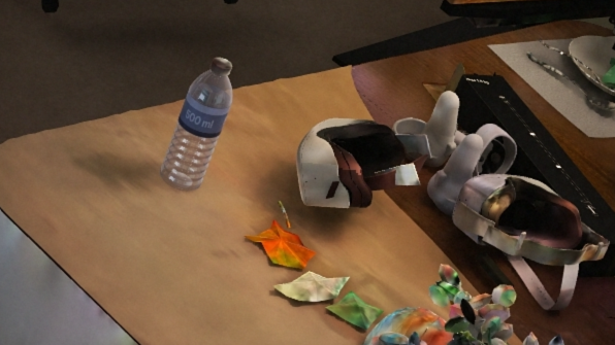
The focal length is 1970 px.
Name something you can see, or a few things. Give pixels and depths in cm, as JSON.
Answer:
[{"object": "green paper decoration", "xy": [355, 314], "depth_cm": 262.4}, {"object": "water bottle", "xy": [203, 98], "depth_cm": 267.3}, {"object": "vr headset", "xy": [328, 162], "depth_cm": 274.9}, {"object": "cream paper decoration", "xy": [327, 288], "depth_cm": 264.4}, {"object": "artificial flowers", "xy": [472, 317], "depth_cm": 243.9}]

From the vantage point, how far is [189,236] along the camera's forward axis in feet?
8.733

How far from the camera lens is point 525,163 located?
3.032m

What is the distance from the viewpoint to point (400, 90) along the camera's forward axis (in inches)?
126.70

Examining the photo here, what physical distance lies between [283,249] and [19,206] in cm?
36.7

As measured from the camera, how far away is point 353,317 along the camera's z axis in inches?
103.15

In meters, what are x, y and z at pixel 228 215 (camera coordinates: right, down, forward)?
(-0.110, 0.060, 2.736)

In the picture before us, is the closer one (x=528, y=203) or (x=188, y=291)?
(x=188, y=291)

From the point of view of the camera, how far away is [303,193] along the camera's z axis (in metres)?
2.771

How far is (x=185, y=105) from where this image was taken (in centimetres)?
269.9

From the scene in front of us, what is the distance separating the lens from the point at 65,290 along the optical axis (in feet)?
8.208

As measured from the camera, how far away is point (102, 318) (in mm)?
2465

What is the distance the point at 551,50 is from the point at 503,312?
1061 mm

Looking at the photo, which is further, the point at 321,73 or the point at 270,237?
the point at 321,73

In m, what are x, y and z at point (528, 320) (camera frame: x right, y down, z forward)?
(0.311, 0.209, 2.770)

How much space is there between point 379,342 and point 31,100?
198.5 cm

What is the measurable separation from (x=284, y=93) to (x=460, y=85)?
1.002 ft

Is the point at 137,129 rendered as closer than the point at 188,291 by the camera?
No
